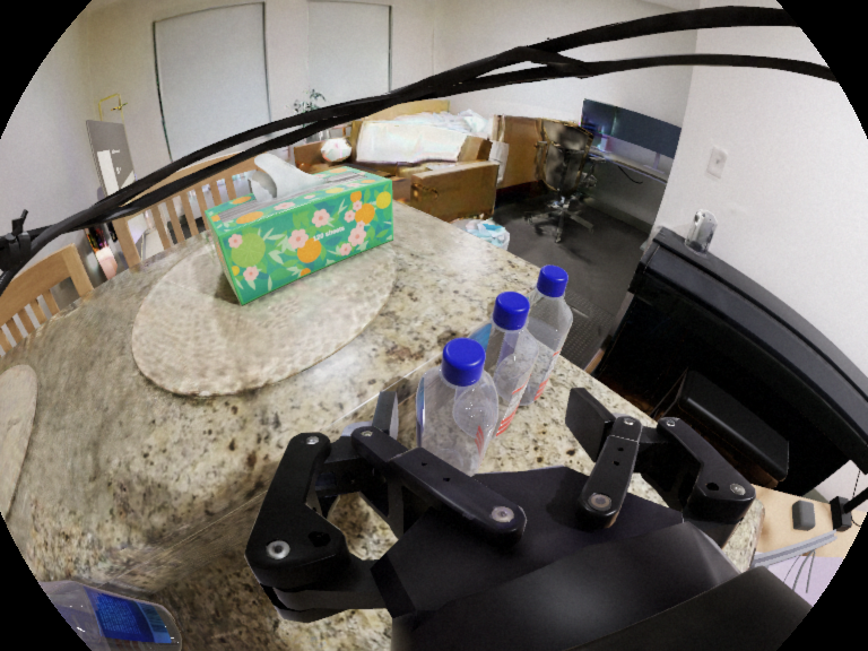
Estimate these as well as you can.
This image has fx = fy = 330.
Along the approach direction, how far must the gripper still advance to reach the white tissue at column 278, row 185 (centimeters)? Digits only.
21.9
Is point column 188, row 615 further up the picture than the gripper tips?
No
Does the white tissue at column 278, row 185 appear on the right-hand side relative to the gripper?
No
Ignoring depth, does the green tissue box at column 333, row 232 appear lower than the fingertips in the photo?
No
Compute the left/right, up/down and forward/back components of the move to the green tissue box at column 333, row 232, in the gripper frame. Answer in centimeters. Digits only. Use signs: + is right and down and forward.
(-13.7, -10.6, 24.0)
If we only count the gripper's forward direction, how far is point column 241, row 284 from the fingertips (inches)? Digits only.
6.8
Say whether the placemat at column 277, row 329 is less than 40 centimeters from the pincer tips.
Yes
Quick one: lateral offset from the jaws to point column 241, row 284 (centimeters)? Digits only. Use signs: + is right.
-23.3
